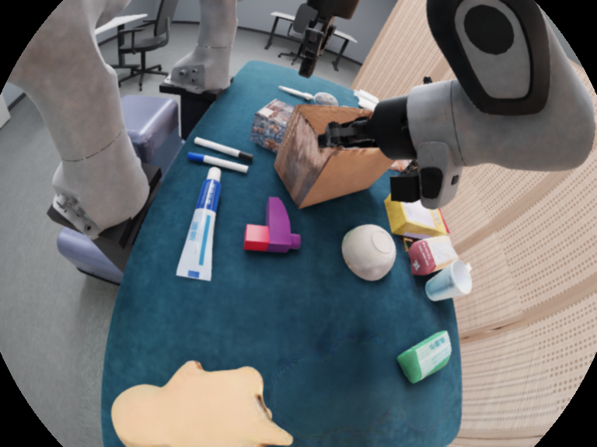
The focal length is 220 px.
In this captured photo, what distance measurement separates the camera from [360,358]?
32.1cm

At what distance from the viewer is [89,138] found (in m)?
0.17

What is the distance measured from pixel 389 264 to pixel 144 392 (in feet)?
1.40

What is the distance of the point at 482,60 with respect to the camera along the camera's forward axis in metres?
0.08

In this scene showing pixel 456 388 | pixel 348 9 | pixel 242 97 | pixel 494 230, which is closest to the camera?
pixel 348 9

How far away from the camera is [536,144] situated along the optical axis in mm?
89

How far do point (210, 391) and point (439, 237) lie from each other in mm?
533

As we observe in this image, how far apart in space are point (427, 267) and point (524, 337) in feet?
2.26

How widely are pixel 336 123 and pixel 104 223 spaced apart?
0.37 metres

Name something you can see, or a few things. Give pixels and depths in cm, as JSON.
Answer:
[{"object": "white marker", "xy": [238, 167], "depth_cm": 43.9}, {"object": "white mug", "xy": [460, 275], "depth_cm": 40.7}]

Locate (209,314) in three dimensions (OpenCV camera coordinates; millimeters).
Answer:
(-130, 133, 291)

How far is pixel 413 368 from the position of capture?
0.30 metres

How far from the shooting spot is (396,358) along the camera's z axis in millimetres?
336

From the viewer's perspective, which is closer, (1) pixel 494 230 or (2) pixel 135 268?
(2) pixel 135 268

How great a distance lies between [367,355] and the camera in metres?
0.33

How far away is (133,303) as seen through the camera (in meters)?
0.26

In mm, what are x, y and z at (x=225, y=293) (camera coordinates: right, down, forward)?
(-110, 107, 316)

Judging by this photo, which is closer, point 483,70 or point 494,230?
point 483,70
